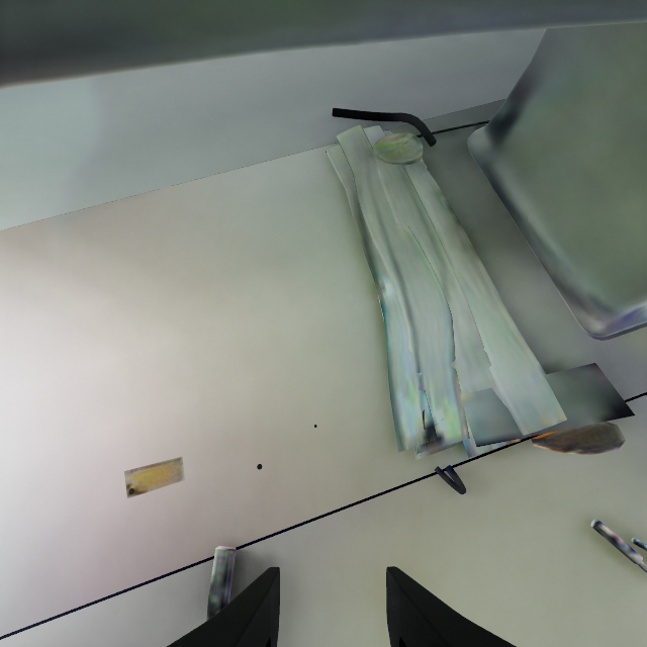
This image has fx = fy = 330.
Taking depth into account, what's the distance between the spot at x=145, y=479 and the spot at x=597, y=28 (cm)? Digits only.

23.2

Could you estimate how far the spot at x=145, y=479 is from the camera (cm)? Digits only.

13.1

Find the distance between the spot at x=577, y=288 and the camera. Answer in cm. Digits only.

14.8

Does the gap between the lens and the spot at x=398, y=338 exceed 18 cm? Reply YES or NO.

NO

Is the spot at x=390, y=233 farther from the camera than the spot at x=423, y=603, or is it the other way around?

spot at x=390, y=233

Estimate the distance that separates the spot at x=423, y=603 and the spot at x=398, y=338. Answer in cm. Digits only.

9.1

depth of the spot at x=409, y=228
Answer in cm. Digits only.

15.3

